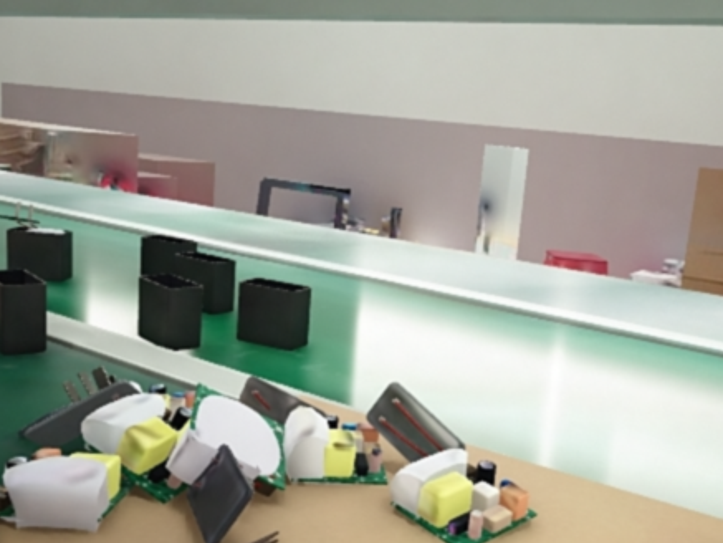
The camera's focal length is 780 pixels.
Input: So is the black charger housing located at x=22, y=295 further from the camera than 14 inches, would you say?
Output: Yep
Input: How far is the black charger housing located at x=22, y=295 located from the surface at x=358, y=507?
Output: 13 inches
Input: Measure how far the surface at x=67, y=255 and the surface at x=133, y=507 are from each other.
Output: 22 inches
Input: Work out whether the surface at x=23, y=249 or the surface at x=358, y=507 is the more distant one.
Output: The surface at x=23, y=249
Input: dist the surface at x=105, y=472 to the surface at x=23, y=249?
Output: 22 inches
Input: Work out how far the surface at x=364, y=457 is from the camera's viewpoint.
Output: 16 inches
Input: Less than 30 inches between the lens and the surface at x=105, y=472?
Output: Yep
